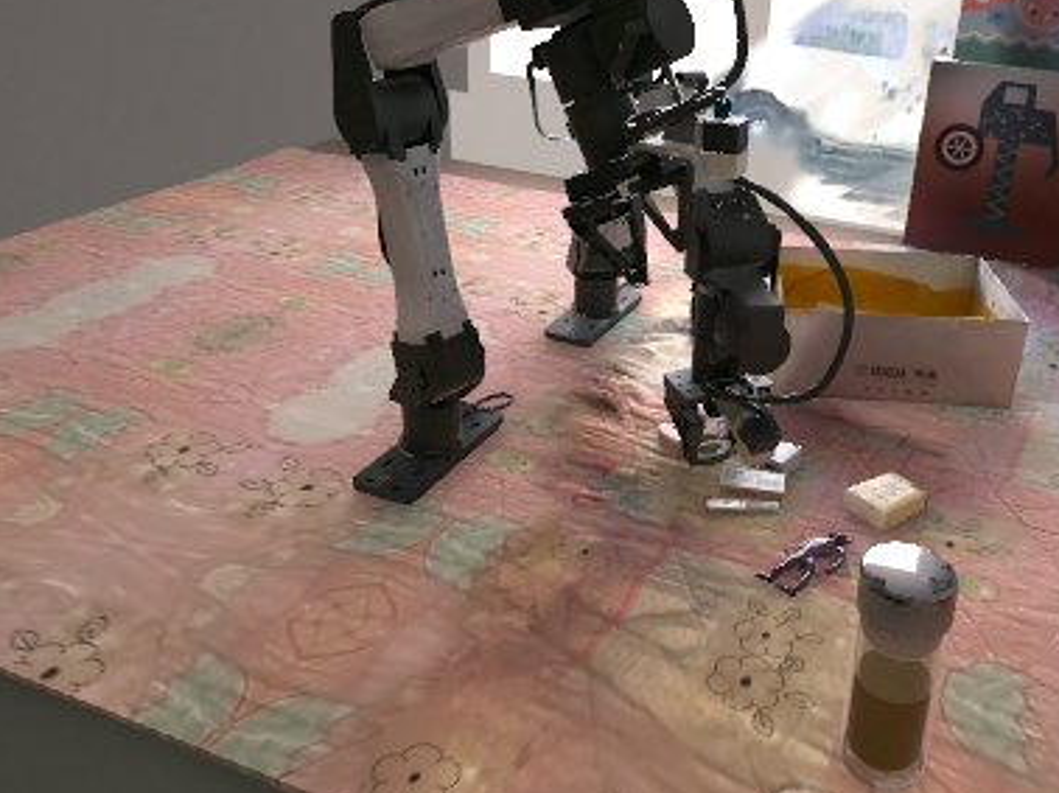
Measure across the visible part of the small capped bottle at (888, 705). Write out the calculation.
Actual size ≈ 6.4 cm
Opposite edges: (844, 697), (935, 714)
Size in the image = √((935 − 844)² + (714 − 697)²) = 93 px
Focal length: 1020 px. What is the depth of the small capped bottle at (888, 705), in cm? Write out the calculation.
Depth = focal length × actual size ÷ size in the image = 1020 × 6.4 ÷ 93 = 70.2 cm
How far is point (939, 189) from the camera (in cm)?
182.3
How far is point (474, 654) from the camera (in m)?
0.854
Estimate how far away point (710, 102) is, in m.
0.794
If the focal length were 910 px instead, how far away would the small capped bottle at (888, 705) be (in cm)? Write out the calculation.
Depth = focal length × actual size ÷ size in the image = 910 × 6.4 ÷ 93 = 62.6 cm
